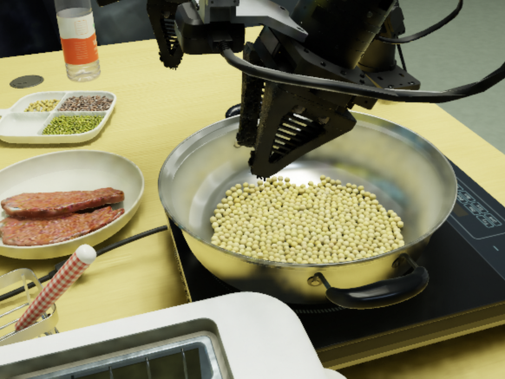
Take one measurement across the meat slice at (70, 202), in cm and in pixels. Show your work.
Actual span ~ 14.2 cm
Endpoints: (1, 207), (123, 199)
Apparent span = sqrt((123 - 1)**2 + (207 - 199)**2) = 122 px
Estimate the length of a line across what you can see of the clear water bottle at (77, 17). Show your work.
Actual span ~ 6.1 cm
Endpoints: (57, 21), (92, 15)
Apparent span = sqrt((92 - 57)**2 + (21 - 15)**2) = 36 px
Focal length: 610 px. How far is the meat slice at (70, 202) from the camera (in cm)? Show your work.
Distance from the camera = focal length * actual span / apparent span = 610 * 14.2 / 122 = 71.0 cm
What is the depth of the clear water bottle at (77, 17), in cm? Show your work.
Distance from the camera = focal length * actual span / apparent span = 610 * 6.1 / 36 = 103.4 cm
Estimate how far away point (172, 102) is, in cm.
103.4
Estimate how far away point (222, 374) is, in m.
0.34
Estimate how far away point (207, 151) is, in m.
0.66
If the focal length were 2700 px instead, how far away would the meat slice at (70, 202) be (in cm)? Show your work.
Distance from the camera = focal length * actual span / apparent span = 2700 * 14.2 / 122 = 314.3 cm
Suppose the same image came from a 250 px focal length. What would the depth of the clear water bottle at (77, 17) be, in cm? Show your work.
Distance from the camera = focal length * actual span / apparent span = 250 * 6.1 / 36 = 42.4 cm
